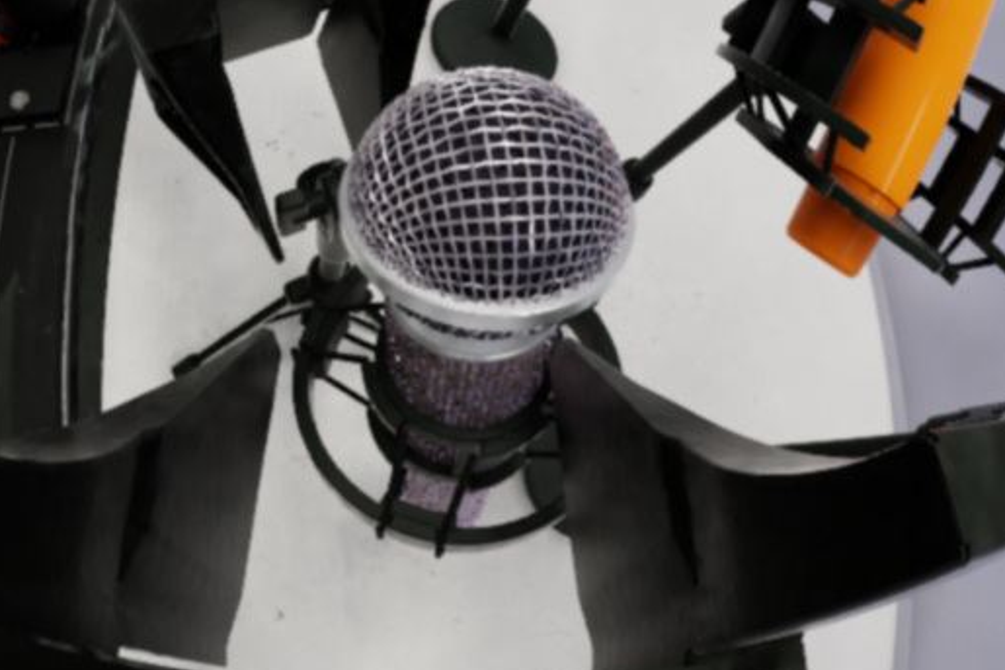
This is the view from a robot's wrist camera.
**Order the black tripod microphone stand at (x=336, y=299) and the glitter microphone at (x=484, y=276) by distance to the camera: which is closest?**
glitter microphone

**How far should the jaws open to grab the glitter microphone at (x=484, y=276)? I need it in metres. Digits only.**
0.047

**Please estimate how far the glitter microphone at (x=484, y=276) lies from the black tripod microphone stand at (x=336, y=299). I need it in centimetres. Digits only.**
9.4

